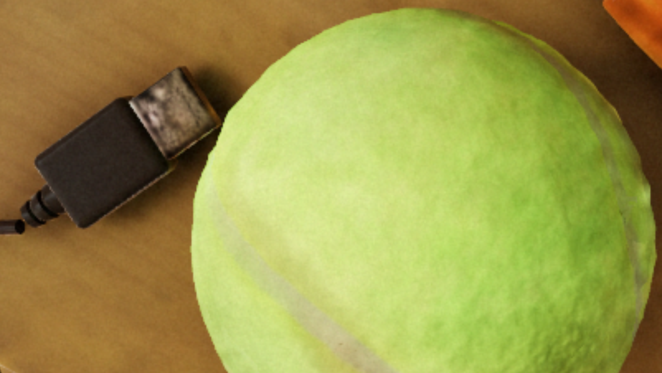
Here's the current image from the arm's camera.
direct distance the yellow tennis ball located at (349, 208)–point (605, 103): 3.8 centimetres.
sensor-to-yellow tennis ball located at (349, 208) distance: 8.7 centimetres.
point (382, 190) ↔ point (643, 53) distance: 7.6 centimetres.
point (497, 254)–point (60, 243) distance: 9.6 centimetres.
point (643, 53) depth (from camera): 14.1 centimetres.
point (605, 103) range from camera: 10.3 centimetres.
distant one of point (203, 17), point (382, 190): Point (203, 17).
